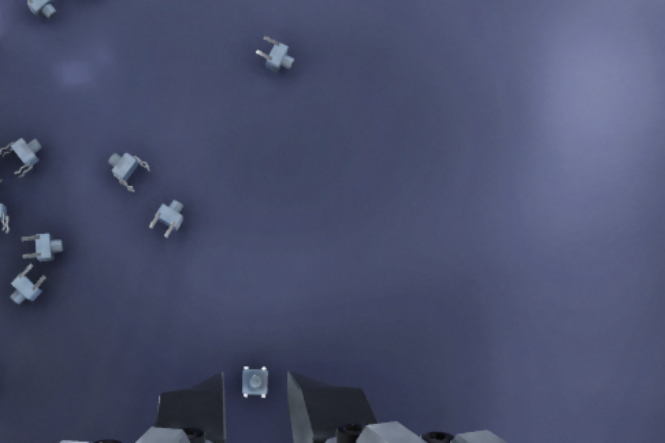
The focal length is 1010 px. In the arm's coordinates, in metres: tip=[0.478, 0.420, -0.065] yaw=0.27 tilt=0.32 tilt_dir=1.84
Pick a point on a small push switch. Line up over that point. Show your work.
Small push switch: pixel (252, 378)
Going straight down, the gripper lands at: (252, 384)
Offset right in the image ~ 0.001 m
Offset up in the image ~ 0.002 m
Image right, in the arm's axes = (cos(yaw), sin(yaw)) = (cos(0.27), sin(0.27)) = (0.964, 0.267)
Image up, in the arm's axes = (-sin(yaw), cos(yaw)) = (-0.267, 0.964)
Move = offset right * image right + offset up * image up = 0.001 * (0.964, 0.267) + 0.002 * (-0.267, 0.964) = (0.000, 0.002) m
New position = tip + move = (0.478, 0.420) + (0.000, 0.002) = (0.478, 0.422) m
Distance to move = sqrt(0.000**2 + 0.002**2) = 0.002 m
Lined up to begin with (within 0.02 m)? 0.002 < 0.02, so yes
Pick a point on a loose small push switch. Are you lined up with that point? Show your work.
Loose small push switch: pixel (174, 216)
Going straight down, the gripper lands at: (252, 384)
Offset right in the image ~ -0.018 m
Offset up in the image ~ 0.042 m
Image right, in the arm's axes = (cos(yaw), sin(yaw)) = (cos(0.27), sin(0.27)) = (0.964, 0.267)
Image up, in the arm's axes = (-sin(yaw), cos(yaw)) = (-0.267, 0.964)
Move = offset right * image right + offset up * image up = -0.018 * (0.964, 0.267) + 0.042 * (-0.267, 0.964) = (-0.029, 0.036) m
New position = tip + move = (0.478, 0.420) + (-0.029, 0.036) = (0.449, 0.456) m
Distance to move = sqrt((-0.029)**2 + 0.036**2) = 0.046 m
Lined up (within 0.02 m)? 0.046 >= 0.02, so no
